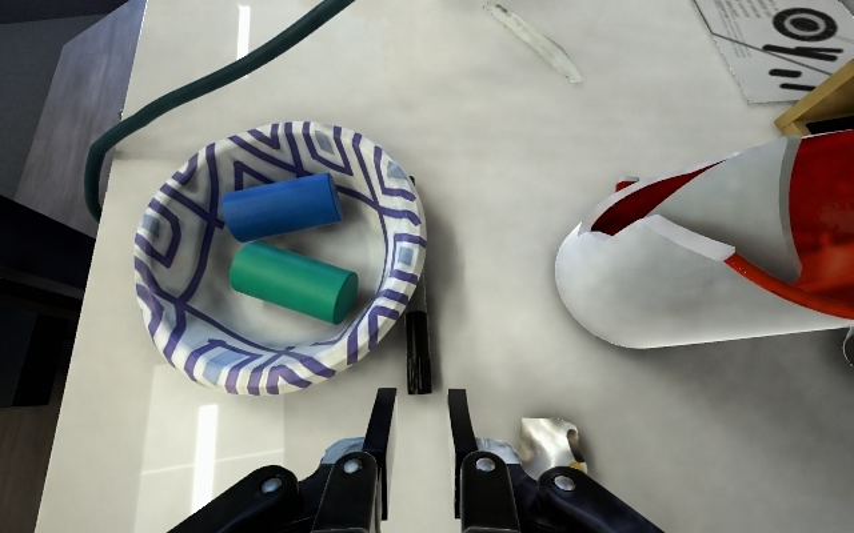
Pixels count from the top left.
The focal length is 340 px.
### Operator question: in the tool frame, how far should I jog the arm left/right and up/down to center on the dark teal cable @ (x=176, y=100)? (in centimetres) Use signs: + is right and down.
(-14.9, -14.1)

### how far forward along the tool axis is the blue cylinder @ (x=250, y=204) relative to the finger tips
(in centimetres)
6.6

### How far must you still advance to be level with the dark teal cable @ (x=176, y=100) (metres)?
0.097

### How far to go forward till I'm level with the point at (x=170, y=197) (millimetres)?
62

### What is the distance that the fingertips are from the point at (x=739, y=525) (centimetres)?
16.4

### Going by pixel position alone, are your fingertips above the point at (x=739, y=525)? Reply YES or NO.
YES.

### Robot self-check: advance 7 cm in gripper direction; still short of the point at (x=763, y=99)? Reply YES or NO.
YES.

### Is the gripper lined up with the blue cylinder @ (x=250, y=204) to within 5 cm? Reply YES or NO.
NO.

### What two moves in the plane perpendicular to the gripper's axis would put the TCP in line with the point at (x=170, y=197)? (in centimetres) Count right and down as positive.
(-13.4, -8.3)

